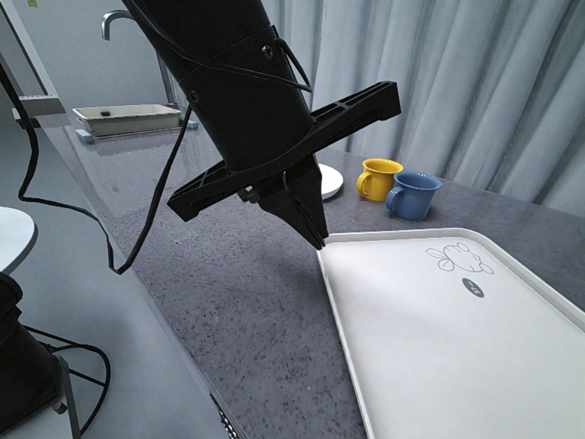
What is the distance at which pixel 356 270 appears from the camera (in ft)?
0.99

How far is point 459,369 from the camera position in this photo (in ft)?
0.68

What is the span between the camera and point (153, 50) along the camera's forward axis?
1285 millimetres

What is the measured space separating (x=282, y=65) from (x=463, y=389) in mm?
275

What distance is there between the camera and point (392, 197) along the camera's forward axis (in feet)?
1.26

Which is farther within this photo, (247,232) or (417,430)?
(247,232)

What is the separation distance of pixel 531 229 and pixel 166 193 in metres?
0.67

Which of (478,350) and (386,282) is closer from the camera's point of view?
(478,350)

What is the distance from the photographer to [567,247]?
354 mm

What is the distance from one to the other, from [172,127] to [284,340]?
3.169 feet

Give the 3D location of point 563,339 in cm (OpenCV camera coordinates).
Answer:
(27.0, 11.9, 23.0)

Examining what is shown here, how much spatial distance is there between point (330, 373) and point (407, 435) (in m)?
0.07

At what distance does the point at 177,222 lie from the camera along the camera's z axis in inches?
15.20

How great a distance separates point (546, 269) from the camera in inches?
12.35

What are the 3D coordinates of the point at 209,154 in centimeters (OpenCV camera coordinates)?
(-24.3, -19.0, 67.4)

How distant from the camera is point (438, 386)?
0.638 ft

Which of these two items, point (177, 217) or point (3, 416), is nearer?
point (3, 416)
